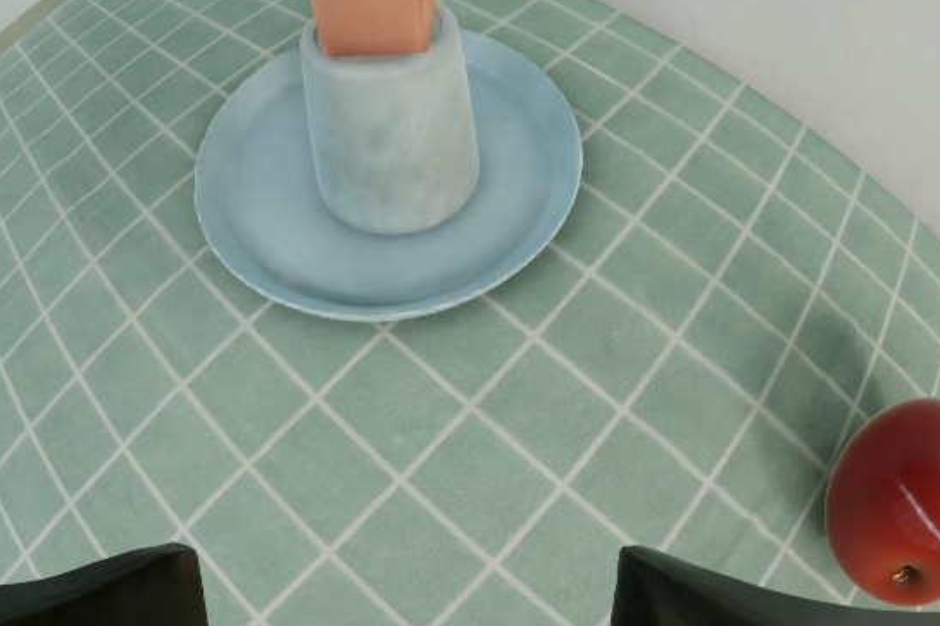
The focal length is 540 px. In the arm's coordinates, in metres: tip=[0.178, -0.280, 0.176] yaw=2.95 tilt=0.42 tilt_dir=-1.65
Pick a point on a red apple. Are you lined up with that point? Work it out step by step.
Red apple: at (921, 475)
Where the gripper would land: (429, 568)
Gap right in the image ~ 0.164 m
Gap up in the image ~ 0.011 m
Image right, in the arm's axes = (cos(yaw), sin(yaw)) = (cos(2.95), sin(2.95)) = (-0.982, 0.190)
Image up, in the arm's axes = (-sin(yaw), cos(yaw)) = (-0.190, -0.982)
Move = gap right * image right + gap up * image up = 0.164 * (-0.982, 0.190) + 0.011 * (-0.190, -0.982) = (-0.163, 0.020) m
New position = tip + move = (0.178, -0.280) + (-0.163, 0.020) = (0.015, -0.260) m
Length of the move = sqrt((-0.163)**2 + 0.020**2) = 0.164 m
Lined up (within 0.02 m)? 0.164 >= 0.02, so no
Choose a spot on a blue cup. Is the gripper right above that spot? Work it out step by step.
Blue cup: at (397, 166)
Where the gripper would land: (429, 568)
Gap right in the image ~ -0.010 m
Gap up in the image ~ 0.141 m
Image right, in the arm's axes = (cos(yaw), sin(yaw)) = (cos(2.95), sin(2.95)) = (-0.982, 0.190)
Image up, in the arm's axes = (-sin(yaw), cos(yaw)) = (-0.190, -0.982)
Move = gap right * image right + gap up * image up = -0.010 * (-0.982, 0.190) + 0.141 * (-0.190, -0.982) = (-0.017, -0.140) m
New position = tip + move = (0.178, -0.280) + (-0.017, -0.140) = (0.161, -0.420) m
Length of the move = sqrt((-0.017)**2 + (-0.140)**2) = 0.141 m
Lined up (within 0.02 m)? 0.141 >= 0.02, so no
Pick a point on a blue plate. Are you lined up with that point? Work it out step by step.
Blue plate: at (295, 245)
Where the gripper would land: (429, 568)
Gap right in the image ~ -0.059 m
Gap up in the image ~ 0.133 m
Image right, in the arm's axes = (cos(yaw), sin(yaw)) = (cos(2.95), sin(2.95)) = (-0.982, 0.190)
Image up, in the arm's axes = (-sin(yaw), cos(yaw)) = (-0.190, -0.982)
Move = gap right * image right + gap up * image up = -0.059 * (-0.982, 0.190) + 0.133 * (-0.190, -0.982) = (0.033, -0.142) m
New position = tip + move = (0.178, -0.280) + (0.033, -0.142) = (0.211, -0.422) m
Length of the move = sqrt(0.033**2 + (-0.142)**2) = 0.146 m
Lined up (within 0.02 m)? 0.146 >= 0.02, so no
